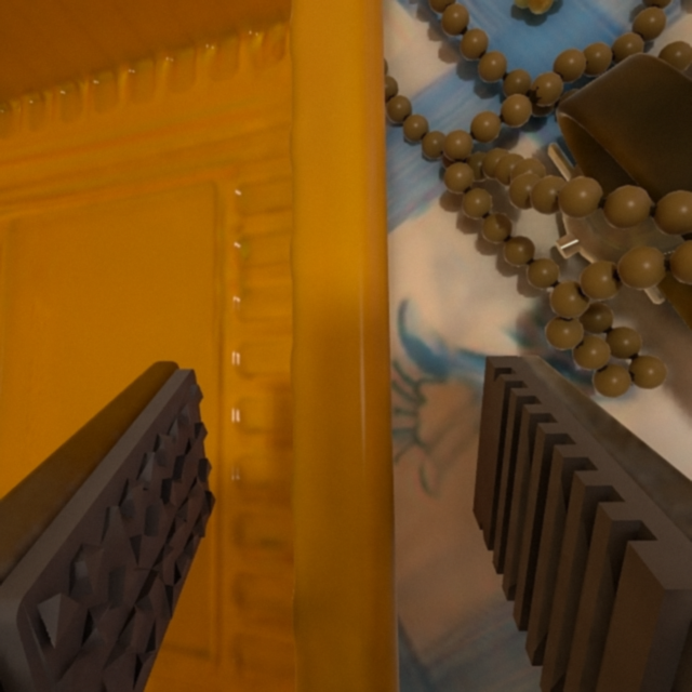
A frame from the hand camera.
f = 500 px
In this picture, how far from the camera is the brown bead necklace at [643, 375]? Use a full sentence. The brown bead necklace at [643, 375] is at a depth of 0.091 metres.
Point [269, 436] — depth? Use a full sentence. Looking through the camera, point [269, 436] is about 0.130 metres away.
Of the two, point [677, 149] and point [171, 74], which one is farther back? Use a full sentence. Of the two, point [677, 149] and point [171, 74], the farther is point [171, 74].
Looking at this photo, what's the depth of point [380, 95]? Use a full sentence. The photo places point [380, 95] at a depth of 0.064 metres.
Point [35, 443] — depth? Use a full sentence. From the viewpoint of this photo, point [35, 443] is 0.161 metres away.
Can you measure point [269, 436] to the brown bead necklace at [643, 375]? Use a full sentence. Point [269, 436] and the brown bead necklace at [643, 375] sit about 0.085 metres from each other.
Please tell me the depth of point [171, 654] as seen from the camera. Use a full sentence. The range from the camera to point [171, 654] is 0.135 metres.
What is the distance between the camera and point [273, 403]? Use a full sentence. Relative to the camera, point [273, 403] sits at a depth of 0.132 metres.
